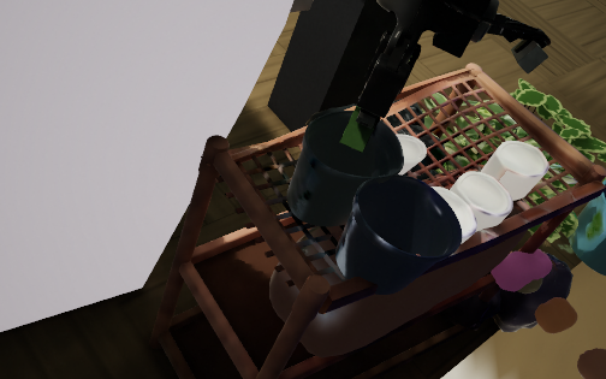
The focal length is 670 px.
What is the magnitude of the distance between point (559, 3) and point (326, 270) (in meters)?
1.735

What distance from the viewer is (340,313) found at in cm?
61.0

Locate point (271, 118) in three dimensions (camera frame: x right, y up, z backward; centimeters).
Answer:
(-5.7, 12.7, -120.1)

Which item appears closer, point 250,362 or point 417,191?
point 417,191

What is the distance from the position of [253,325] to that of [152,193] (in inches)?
6.86

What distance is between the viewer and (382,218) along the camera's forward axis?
60.8cm

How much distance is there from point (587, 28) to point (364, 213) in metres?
1.623

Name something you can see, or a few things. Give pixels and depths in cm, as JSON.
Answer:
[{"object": "white pot", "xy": [491, 200], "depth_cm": 65.0}, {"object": "variegated leaf plant", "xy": [581, 143], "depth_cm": 115.1}, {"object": "dark pot", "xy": [428, 221], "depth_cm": 58.5}]

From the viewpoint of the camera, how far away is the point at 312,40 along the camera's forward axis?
3.547 ft

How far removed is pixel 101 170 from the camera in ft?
1.845

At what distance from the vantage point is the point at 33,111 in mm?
450

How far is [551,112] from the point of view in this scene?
3.619 feet

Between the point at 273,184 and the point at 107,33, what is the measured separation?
0.796 feet

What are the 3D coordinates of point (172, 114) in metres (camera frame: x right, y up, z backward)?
(-0.105, 0.060, -0.538)

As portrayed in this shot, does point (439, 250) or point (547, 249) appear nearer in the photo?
point (439, 250)

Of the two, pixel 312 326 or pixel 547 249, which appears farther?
pixel 547 249

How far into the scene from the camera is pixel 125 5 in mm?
402

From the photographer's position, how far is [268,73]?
1.292 meters
